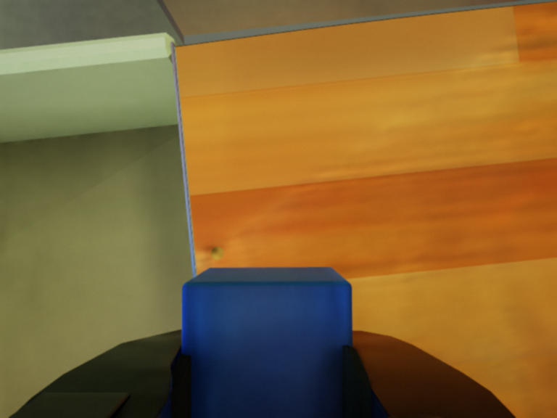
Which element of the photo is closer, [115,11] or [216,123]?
[216,123]

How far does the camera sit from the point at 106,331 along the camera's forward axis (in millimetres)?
234

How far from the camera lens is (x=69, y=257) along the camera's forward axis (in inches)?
9.28

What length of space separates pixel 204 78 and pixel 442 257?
0.092m

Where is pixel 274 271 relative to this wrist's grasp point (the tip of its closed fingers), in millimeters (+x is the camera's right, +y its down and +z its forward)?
(1, -24, 2)

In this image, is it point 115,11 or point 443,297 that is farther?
point 115,11

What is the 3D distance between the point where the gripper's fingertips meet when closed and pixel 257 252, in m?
0.052

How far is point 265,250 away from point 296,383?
66 millimetres

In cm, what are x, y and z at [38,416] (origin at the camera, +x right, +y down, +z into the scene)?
(-2.7, 2.4, 5.3)

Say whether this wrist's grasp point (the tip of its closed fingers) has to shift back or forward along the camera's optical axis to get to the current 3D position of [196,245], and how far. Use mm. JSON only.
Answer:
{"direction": "forward", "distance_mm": 46}

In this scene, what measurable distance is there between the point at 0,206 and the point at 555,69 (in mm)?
248

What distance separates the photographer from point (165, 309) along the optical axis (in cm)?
23.4

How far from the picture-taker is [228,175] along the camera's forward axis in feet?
0.473

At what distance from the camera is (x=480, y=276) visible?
0.143 m

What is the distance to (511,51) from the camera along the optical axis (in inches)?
5.71

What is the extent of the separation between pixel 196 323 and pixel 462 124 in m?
0.106

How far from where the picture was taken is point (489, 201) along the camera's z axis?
0.470 ft

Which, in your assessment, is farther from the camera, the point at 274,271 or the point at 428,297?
the point at 428,297

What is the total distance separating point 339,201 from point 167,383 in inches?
3.56

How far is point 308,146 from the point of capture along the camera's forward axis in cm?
14.4

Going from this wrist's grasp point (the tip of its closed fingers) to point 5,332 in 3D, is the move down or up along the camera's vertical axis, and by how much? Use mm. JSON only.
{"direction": "down", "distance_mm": 24}

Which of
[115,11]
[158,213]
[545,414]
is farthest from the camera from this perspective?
[115,11]

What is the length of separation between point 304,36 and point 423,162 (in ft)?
0.177

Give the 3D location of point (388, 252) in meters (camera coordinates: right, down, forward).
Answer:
(0.034, 0.013, 0.143)

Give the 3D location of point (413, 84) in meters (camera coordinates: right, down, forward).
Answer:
(0.042, -0.039, 0.145)

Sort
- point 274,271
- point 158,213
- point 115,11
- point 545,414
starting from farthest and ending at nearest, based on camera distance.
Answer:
point 115,11
point 158,213
point 545,414
point 274,271

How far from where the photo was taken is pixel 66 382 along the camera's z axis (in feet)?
0.212
